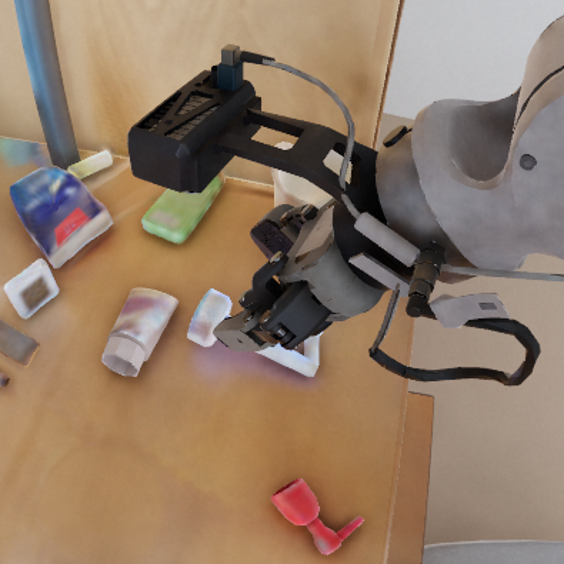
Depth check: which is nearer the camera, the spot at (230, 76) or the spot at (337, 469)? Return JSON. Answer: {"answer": "spot at (230, 76)"}
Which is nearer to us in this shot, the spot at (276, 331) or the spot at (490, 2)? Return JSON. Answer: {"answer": "spot at (276, 331)"}
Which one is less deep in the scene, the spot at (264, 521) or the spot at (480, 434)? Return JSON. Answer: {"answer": "spot at (264, 521)"}
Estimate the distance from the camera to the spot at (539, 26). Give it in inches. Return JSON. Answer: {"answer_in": 59.1}
